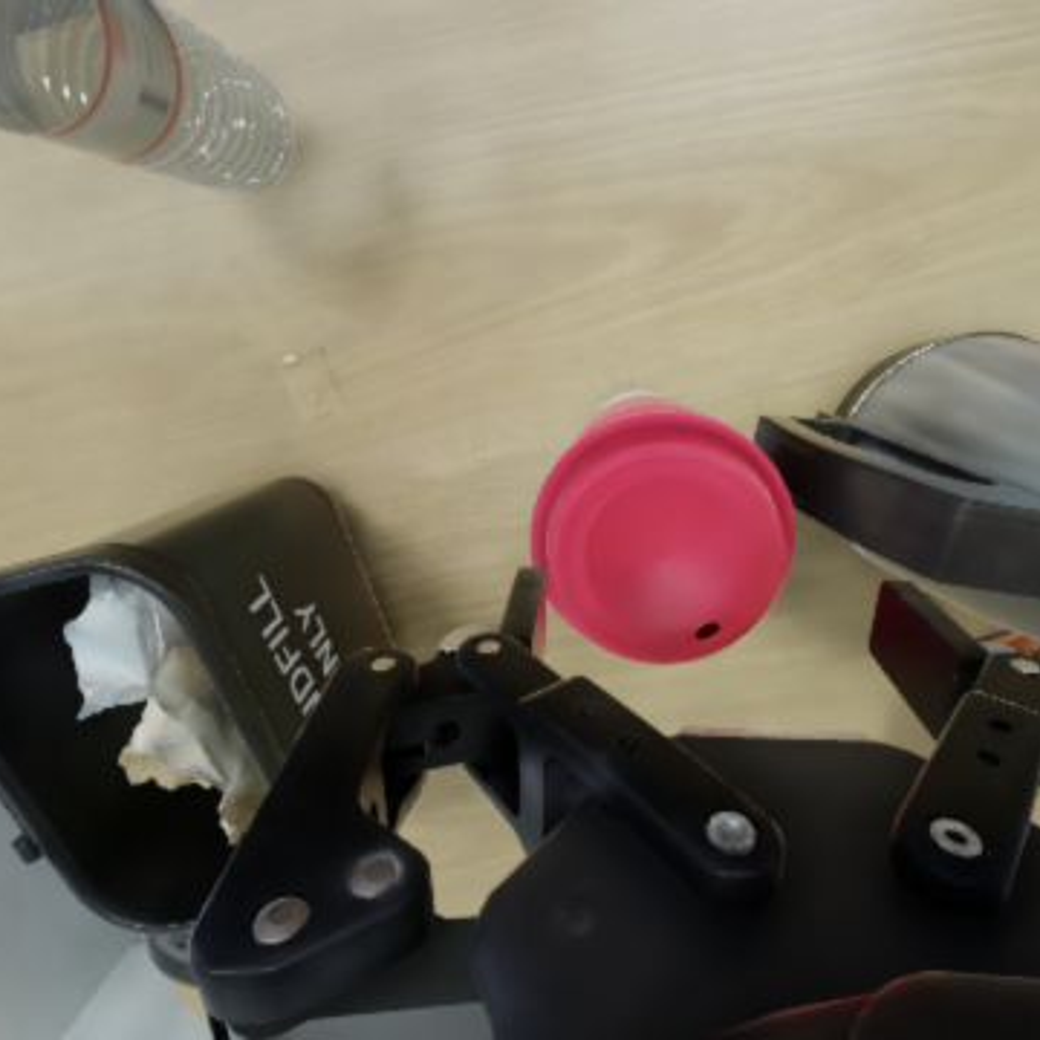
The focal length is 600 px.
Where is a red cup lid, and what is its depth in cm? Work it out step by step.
Location: (709, 561)
Edge pixels: (570, 626), (753, 443)
Apparent size = √((753 - 570)² + (626 - 443)²) = 259 px
True size ≈ 8.8 cm
Distance = focal length · true size / apparent size = 600 · 8.8 / 259 = 20.4 cm
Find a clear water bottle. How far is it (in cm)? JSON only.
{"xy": [76, 50], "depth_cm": 18.9}
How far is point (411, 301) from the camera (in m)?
0.348
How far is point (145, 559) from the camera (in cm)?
23.4
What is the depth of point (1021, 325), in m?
0.339
